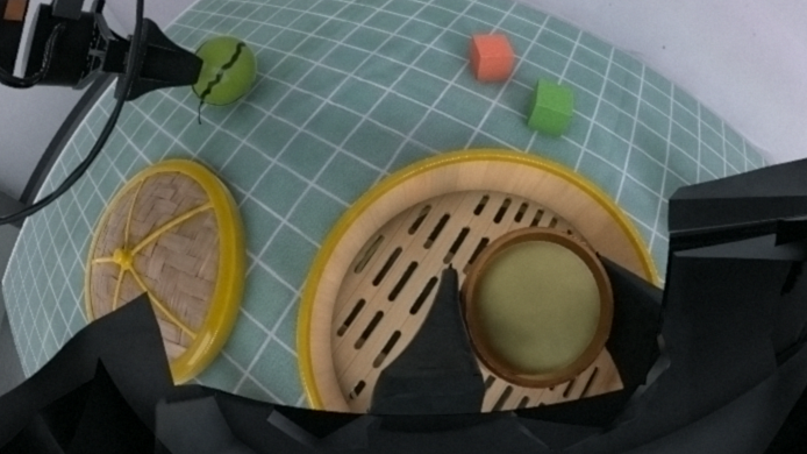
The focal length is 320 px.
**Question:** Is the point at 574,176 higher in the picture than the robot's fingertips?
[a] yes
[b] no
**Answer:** a

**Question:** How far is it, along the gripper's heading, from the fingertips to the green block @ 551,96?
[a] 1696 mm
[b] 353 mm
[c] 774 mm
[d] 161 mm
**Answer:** d

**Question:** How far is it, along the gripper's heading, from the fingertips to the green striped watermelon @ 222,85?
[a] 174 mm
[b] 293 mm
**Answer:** a

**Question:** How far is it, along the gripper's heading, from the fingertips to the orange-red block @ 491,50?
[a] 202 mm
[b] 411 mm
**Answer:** a

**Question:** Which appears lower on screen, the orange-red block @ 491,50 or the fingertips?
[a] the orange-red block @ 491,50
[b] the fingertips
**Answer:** b

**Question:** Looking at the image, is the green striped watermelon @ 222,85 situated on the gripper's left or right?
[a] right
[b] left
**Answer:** b

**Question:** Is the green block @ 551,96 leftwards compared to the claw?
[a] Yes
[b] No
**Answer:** b

